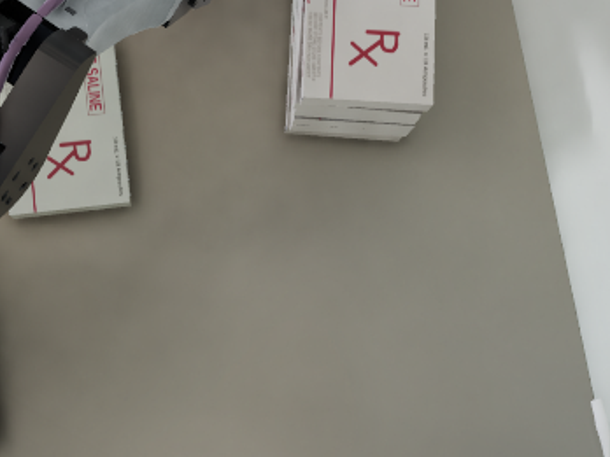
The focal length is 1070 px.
**Quick sanity check: the medicine box at column 386, row 18 more than 0.7 metres out from the camera? (yes/no)**
Yes.

**What depth does the camera see the spot at column 507, row 270 at? Give it in m.**
1.048

**Please report the distance between the lens and the spot at column 481, row 393. Give it in m.**
1.030

**For this image, determine the depth of the spot at column 435, row 288. Give it in m.**
1.039

